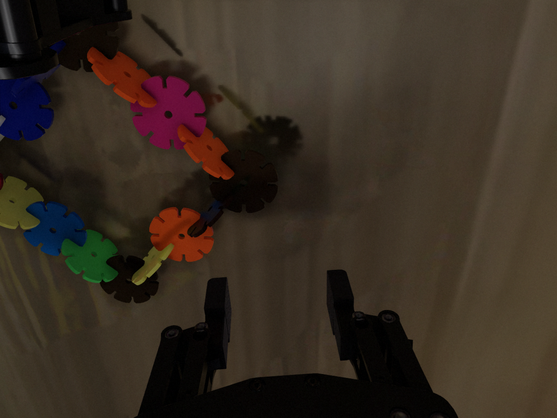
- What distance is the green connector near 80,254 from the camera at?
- Roughly 220 mm from the viewpoint.
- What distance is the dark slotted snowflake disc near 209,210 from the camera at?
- Roughly 211 mm from the viewpoint.
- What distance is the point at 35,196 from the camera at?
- Roughly 223 mm from the viewpoint.
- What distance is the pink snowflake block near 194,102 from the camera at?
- Roughly 182 mm from the viewpoint.
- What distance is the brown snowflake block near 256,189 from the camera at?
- Roughly 202 mm from the viewpoint.
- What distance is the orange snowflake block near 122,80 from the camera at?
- Roughly 173 mm from the viewpoint.
